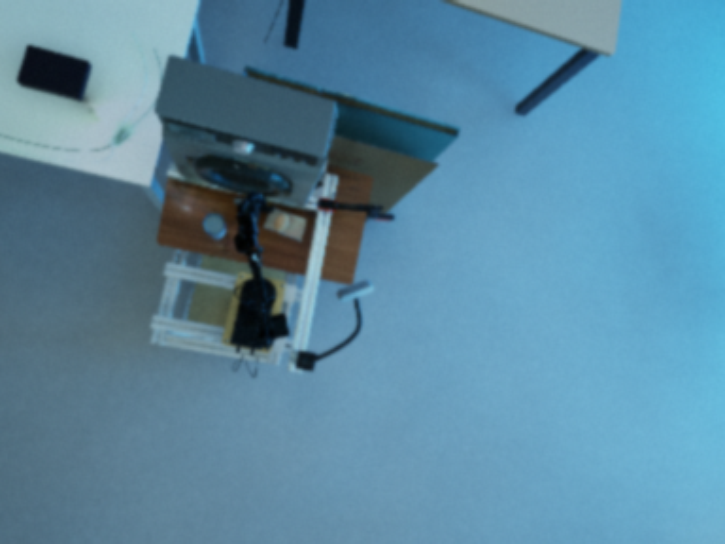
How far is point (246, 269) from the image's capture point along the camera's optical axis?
7.692ft

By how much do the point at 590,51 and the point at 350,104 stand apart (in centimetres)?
108.4

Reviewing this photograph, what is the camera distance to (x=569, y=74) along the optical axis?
234.6cm

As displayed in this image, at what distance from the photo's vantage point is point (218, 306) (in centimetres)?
230.9

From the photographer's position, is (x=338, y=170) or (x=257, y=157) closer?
(x=257, y=157)

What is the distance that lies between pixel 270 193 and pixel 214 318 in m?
0.866

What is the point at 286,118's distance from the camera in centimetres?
132.3

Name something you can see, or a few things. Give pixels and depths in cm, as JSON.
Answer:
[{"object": "washing machine door", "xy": [221, 174], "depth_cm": 157.1}, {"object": "beige cloth", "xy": [299, 225], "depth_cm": 178.9}, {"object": "grey washing machine", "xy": [282, 127], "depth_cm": 131.8}]

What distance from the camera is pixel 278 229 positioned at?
5.740ft

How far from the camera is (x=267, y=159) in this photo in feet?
4.608

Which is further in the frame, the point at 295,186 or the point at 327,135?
the point at 295,186

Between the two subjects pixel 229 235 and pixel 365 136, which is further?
pixel 365 136

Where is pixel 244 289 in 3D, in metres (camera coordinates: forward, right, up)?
(1.602, -0.329, -0.050)

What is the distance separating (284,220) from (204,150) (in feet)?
1.294

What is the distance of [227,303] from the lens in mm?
2317

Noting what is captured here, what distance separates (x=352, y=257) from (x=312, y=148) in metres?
0.550

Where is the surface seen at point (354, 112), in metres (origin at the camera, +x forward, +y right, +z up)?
(1.717, -0.026, 0.485)

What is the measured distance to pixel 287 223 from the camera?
1.764 metres
